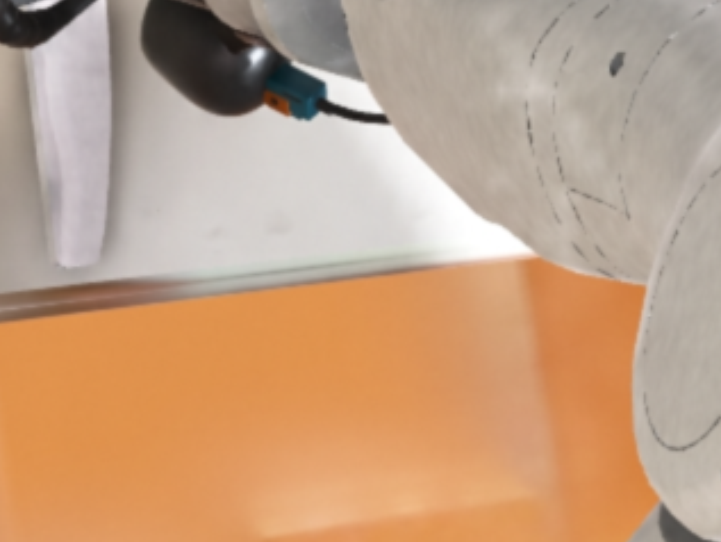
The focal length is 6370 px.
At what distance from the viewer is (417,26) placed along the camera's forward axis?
5.210 feet

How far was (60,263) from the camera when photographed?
189.2 cm

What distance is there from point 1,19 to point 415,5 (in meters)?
0.139

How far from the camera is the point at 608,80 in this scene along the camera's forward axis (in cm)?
149.3

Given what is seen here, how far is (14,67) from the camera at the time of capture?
189.5 cm

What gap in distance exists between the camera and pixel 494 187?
5.138 feet

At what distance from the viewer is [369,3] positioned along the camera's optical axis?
1632mm

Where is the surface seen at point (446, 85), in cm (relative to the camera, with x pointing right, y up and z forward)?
(2.1, 4.6, 157.3)

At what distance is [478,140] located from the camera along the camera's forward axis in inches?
61.42

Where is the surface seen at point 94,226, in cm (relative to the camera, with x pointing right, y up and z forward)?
(-7.9, 1.3, 190.1)

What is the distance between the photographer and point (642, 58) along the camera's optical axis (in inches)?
58.37

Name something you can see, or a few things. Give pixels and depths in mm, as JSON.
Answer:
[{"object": "grey nail file", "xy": [80, 153], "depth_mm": 1901}]
